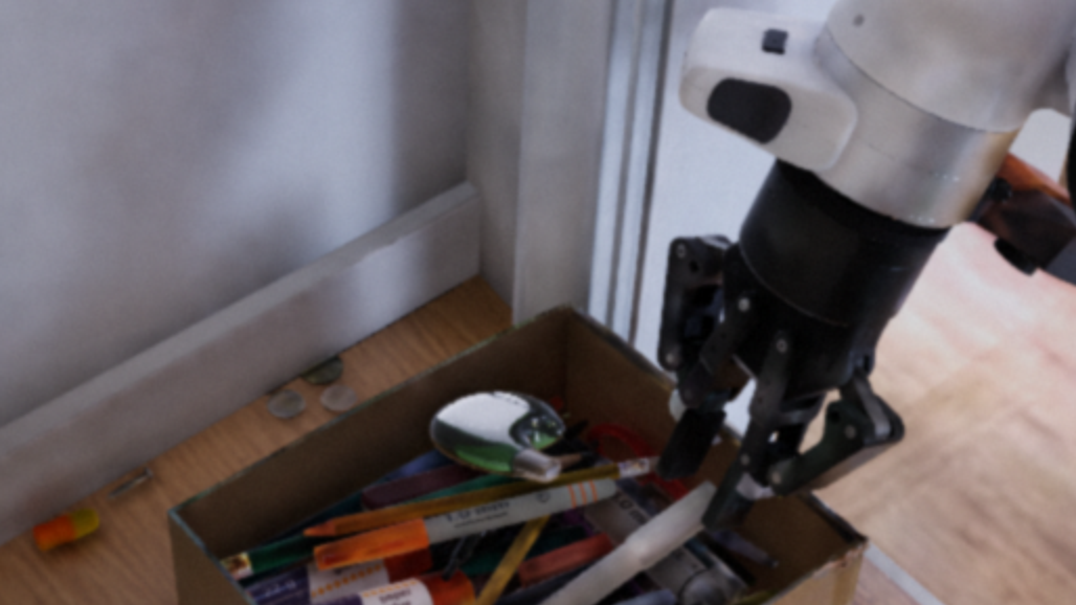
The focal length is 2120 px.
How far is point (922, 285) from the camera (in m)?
2.248
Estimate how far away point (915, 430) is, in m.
2.109
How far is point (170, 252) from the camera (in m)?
0.988
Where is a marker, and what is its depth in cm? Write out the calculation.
Pixel: (583, 495)
Endpoints: (427, 532), (615, 485)
Span in the image = √((615 - 427)² + (532 - 485)²) = 194 px
Physical span ≈ 8.7 cm
Distance = focal length × physical span / span in the image = 2120 × 8.7 / 194 = 95.1 cm
